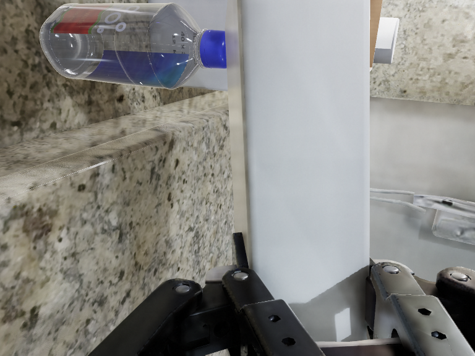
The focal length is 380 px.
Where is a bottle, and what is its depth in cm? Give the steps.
Location: (72, 40)
Endpoints: (122, 83), (124, 3)
Size in the image = sqrt((124 - 122)**2 + (83 - 3)**2) = 80 px
True size ~ 6.9 cm
Depth = focal length * true size / size in the image = 380 * 6.9 / 80 = 32.8 cm
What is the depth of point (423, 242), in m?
1.106
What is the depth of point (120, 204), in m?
0.315
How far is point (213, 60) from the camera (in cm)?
30.5
